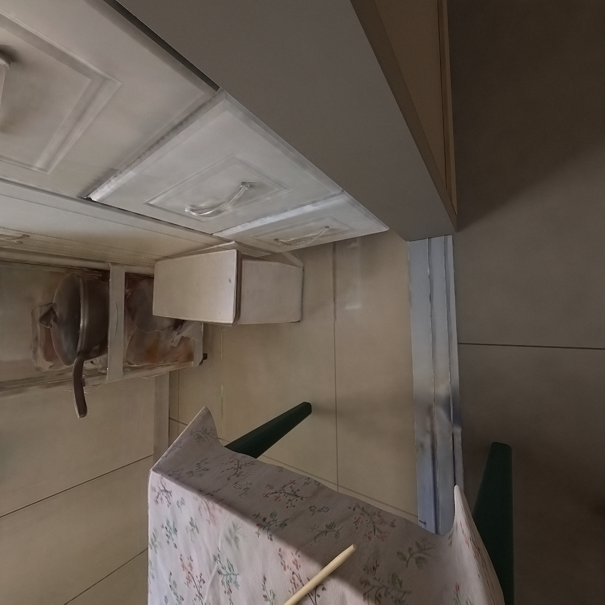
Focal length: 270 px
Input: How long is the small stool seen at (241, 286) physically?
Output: It's about 43.2 cm long.
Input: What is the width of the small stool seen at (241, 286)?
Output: It's about 17.0 cm across.
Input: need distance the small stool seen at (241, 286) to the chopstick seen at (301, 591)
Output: They're about 49.2 cm apart.
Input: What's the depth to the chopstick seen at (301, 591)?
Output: Approximately 25.2 cm.
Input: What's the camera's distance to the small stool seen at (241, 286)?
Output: 60.7 cm.
